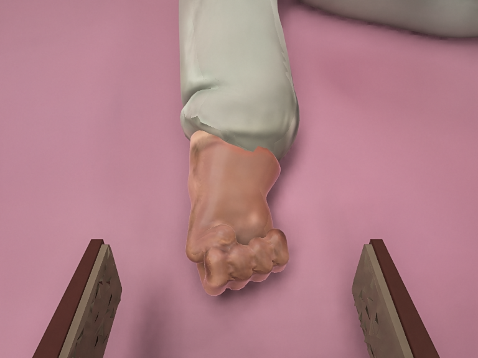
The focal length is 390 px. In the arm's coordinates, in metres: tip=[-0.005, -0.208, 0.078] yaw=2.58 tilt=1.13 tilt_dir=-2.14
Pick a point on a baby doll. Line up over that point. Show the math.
Baby doll: at (224, 53)
Going straight down, the gripper lands at: (237, 279)
Gap right in the image ≈ -0.006 m
Gap up in the image ≈ 0.084 m
Image right, in the arm's axes = (cos(yaw), sin(yaw)) = (cos(2.58), sin(2.58)) = (-0.846, 0.533)
Image up, in the arm's axes = (-sin(yaw), cos(yaw)) = (-0.533, -0.846)
Move = gap right · image right + gap up · image up = -0.006 · (-0.846, 0.533) + 0.084 · (-0.533, -0.846) = (-0.040, -0.074) m
Target = tip + move = (-0.005, -0.208) + (-0.040, -0.074) = (-0.045, -0.282) m
Length of the move = √((-0.040)² + (-0.074)²) = 0.084 m
Already lined up (within 0.02 m)? 0.084 ≥ 0.02, so no
